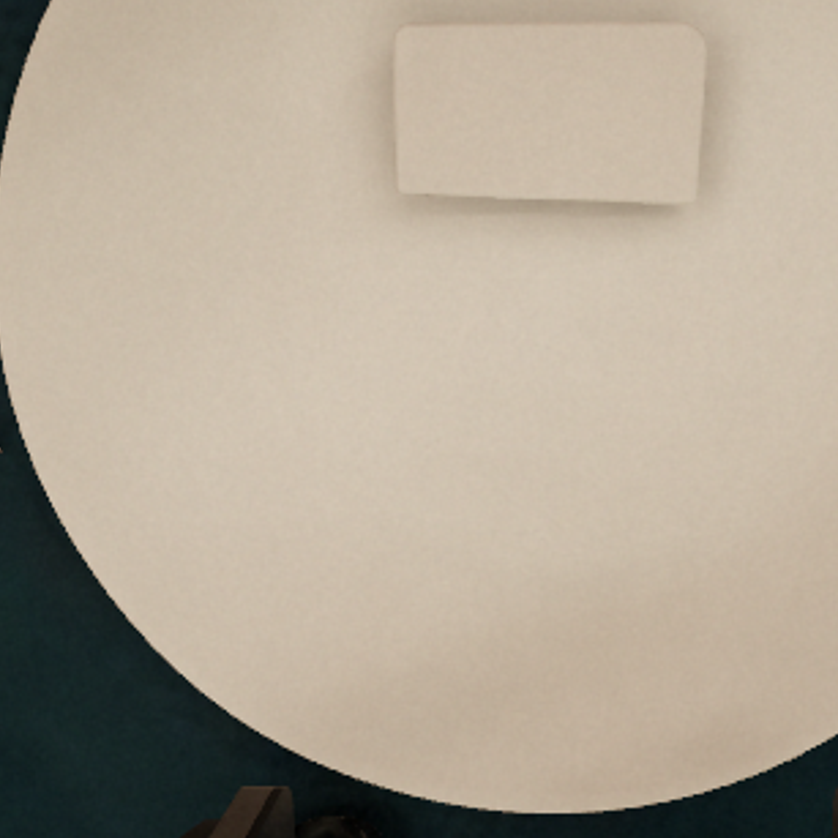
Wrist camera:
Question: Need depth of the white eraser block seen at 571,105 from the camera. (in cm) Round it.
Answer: Looks like 18 centimetres.

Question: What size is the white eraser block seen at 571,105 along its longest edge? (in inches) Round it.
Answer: It measures roughly 2 inches.

